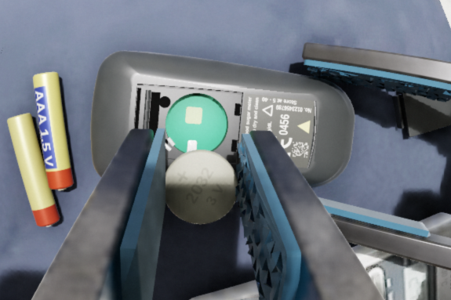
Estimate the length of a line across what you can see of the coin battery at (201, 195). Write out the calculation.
True span ≈ 2.0 cm
Edges: (201, 149), (201, 224)
Span in pixels = 224 − 149 = 75 px
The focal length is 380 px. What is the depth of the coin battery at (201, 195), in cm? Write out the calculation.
Depth = focal length × true span / span in pixels = 380 × 2.0 / 75 = 10.1 cm
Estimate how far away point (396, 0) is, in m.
0.141
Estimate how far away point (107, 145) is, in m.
0.123
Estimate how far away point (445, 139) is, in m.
0.150
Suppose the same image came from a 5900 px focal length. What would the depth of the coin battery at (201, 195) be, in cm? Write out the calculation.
Depth = focal length × true span / span in pixels = 5900 × 2.0 / 75 = 157.3 cm
